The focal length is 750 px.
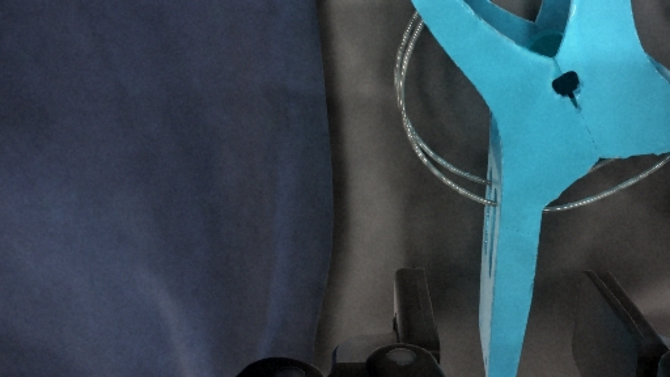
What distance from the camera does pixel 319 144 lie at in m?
0.150

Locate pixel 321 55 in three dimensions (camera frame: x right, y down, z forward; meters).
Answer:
(-0.003, -0.026, 0.145)

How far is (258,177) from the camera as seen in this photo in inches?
5.86

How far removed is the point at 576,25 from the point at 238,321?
3.70 inches

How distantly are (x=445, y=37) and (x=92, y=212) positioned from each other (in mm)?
88

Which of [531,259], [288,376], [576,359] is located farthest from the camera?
[576,359]

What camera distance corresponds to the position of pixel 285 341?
0.530 ft

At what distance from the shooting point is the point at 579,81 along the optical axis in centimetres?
12.6

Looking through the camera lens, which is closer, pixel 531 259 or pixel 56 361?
pixel 531 259

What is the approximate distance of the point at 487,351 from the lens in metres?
0.158

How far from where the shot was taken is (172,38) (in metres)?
0.145

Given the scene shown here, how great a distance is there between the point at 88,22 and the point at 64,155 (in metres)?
0.031

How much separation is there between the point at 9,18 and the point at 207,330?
0.078 metres

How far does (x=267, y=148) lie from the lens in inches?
5.68

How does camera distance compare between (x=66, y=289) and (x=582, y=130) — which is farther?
(x=66, y=289)

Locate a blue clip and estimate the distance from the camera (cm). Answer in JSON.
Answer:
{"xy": [541, 128], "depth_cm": 12.9}

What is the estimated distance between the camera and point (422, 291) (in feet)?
0.501

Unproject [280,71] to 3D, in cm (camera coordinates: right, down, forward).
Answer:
(-1.0, -2.2, 13.8)
